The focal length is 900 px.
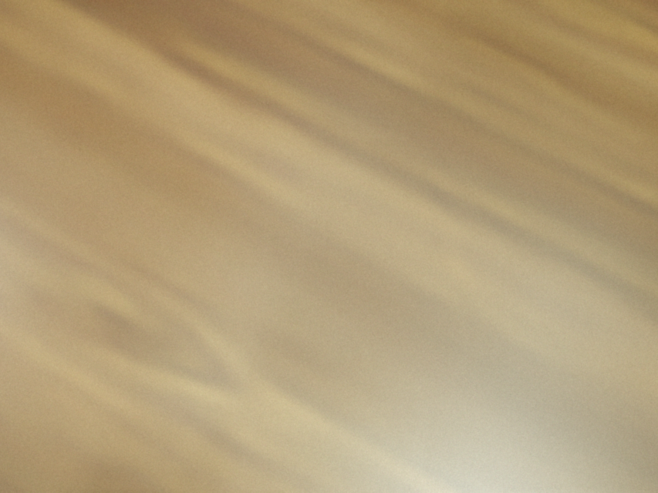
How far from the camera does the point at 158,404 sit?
223 millimetres

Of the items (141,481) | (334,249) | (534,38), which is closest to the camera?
(141,481)

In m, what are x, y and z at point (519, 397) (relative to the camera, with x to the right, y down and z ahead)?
(0.048, 0.038, 0.224)

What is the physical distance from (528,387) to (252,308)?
0.239 ft

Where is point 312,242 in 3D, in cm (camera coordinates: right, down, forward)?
(-0.5, -0.1, 23.9)

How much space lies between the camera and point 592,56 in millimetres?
261

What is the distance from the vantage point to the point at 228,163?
246mm

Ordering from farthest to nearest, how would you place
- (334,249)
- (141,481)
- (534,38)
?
(534,38) > (334,249) > (141,481)

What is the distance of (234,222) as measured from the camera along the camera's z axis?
0.240 m

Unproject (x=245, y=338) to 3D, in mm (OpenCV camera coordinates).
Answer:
(-21, 24, 229)

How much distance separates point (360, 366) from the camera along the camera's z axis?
227 mm

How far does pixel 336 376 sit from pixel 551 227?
0.233 feet

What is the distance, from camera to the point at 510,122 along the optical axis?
0.252 meters

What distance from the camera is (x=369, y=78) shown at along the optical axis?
0.843 feet

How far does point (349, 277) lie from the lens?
235 mm

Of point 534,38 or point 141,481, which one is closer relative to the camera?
point 141,481

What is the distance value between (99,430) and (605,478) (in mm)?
124

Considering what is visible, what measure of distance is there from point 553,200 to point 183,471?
12.0 centimetres

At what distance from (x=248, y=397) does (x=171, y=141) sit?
7.5 cm

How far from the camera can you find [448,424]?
22.2 centimetres

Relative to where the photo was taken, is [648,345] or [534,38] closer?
[648,345]

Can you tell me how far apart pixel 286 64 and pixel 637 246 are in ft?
0.361

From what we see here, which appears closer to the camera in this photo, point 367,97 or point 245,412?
point 245,412
